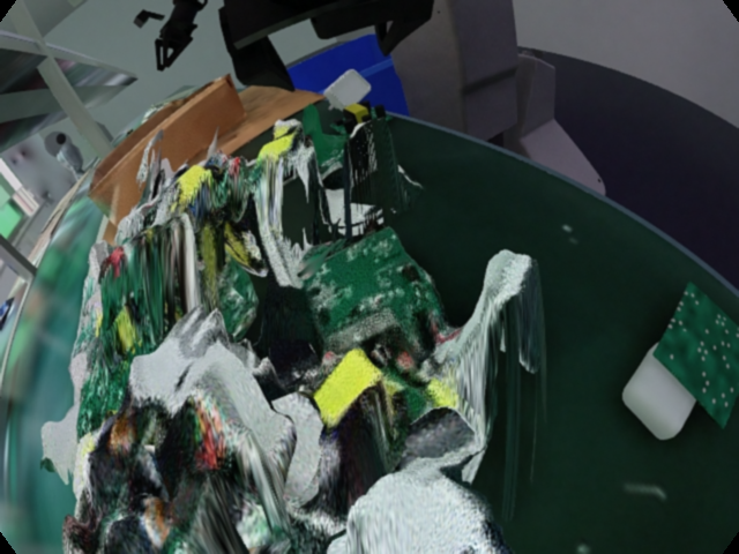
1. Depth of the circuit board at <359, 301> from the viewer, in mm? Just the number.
128
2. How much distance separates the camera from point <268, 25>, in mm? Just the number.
112
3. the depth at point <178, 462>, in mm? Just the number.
55
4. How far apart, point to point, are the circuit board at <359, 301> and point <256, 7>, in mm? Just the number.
163
